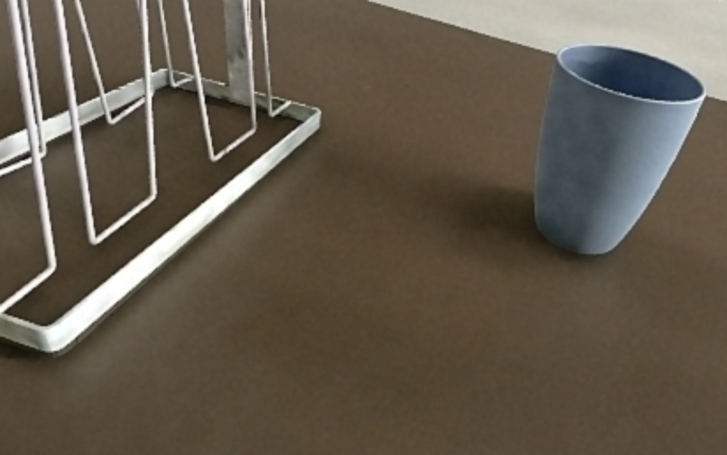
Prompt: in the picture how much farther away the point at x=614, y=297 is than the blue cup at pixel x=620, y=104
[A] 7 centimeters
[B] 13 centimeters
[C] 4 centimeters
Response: [C] 4 centimeters

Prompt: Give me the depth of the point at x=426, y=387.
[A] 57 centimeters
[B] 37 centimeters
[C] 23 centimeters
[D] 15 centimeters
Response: [C] 23 centimeters

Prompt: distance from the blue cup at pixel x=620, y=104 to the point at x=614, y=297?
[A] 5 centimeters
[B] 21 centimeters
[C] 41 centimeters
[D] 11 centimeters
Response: [D] 11 centimeters

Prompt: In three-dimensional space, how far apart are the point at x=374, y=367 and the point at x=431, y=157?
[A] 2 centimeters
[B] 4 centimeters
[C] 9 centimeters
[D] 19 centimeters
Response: [D] 19 centimeters

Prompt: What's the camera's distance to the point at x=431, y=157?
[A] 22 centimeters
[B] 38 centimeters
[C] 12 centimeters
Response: [B] 38 centimeters

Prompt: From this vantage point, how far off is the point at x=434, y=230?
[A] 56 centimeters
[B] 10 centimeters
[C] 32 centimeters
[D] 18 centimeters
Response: [C] 32 centimeters

